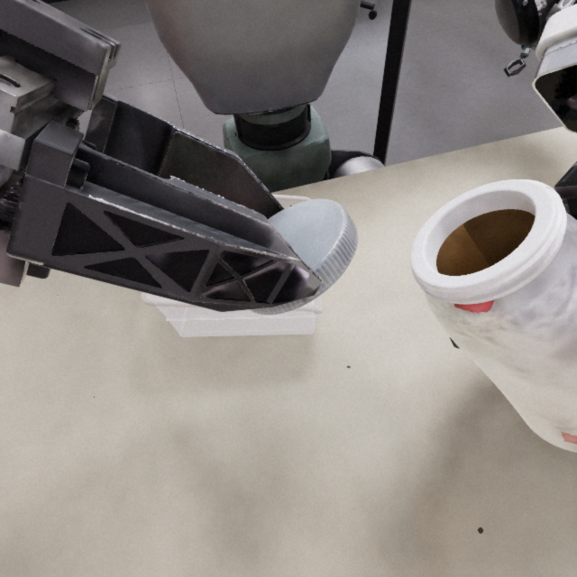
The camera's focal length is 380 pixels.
**Question:** Looking at this photo, what's the depth of point (x=466, y=379)? I need it in cm. Roughly is fine.
**Answer:** 22

**Question:** Looking at this photo, what's the depth of point (x=128, y=218)? I need it in cm. Roughly is fine.
**Answer:** 8

**Question:** Looking at this photo, what's the depth of point (x=226, y=6)? I need it in cm. Roughly is fine.
**Answer:** 30

**Question:** Looking at this photo, what's the depth of point (x=29, y=573)? I need it in cm. Roughly is fine.
**Answer:** 18

**Question:** Looking at this photo, what's the depth of point (x=22, y=290)? I need it in cm. Roughly is fine.
**Answer:** 28

